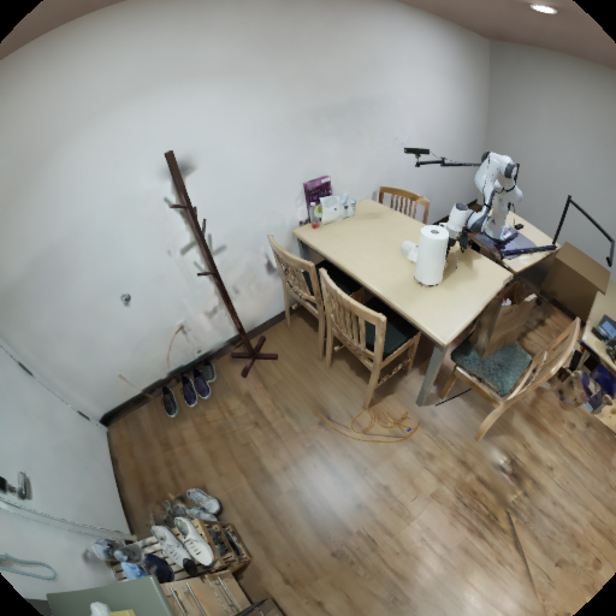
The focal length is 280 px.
(1) I want to know how far the chair at (514,361) is from the white paper towel roll at (433,258). Use feet.
Solution: 2.6 ft
(2) If I'm looking through this camera, how far away is the white paper towel roll at (433,258) in feet?
Solution: 4.1 ft
(3) If you measured straight from the point at (432,69) to the trainer at (208,501) with a ruler, what would you get in feet?
Solution: 12.4 ft
(4) What depth does the camera see the trainer at (208,501) at in feet?
Solution: 4.4 ft
(5) Depth reading at the chair at (514,361) in feet?
Solution: 4.2 ft
(6) Of the two, the point at (436,194) and the point at (194,301), which is closest to the camera?
Solution: the point at (194,301)
(7) Identify whichever of the point at (235,432) and the point at (480,551) lies farther from the camera.
Solution: the point at (235,432)
